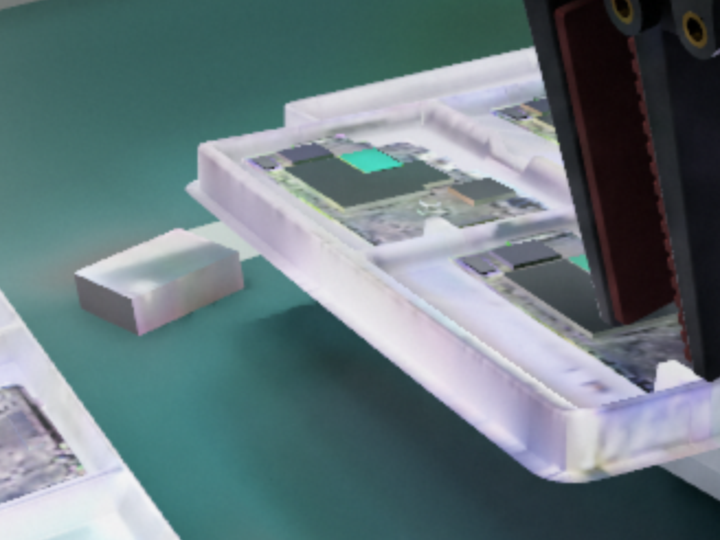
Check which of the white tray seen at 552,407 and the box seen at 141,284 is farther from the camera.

the box

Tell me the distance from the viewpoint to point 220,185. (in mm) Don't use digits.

five hundred fourteen millimetres

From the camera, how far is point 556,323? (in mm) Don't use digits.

four hundred six millimetres

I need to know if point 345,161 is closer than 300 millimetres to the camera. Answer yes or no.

no

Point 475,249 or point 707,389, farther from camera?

point 475,249

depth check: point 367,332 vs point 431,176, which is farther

point 431,176

